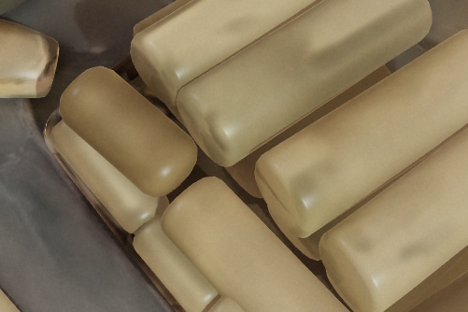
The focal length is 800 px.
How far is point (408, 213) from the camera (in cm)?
44.3
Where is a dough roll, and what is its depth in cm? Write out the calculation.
Pixel: (347, 134)
Endpoints: (362, 92), (412, 167)
Apparent span = √((412 - 362)² + (167 - 92)²) = 90 px
Actual span ≈ 5.3 cm
Distance = focal length × actual span / apparent span = 800 × 5.3 / 90 = 47.1 cm
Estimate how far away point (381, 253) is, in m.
0.434
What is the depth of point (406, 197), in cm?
44.8
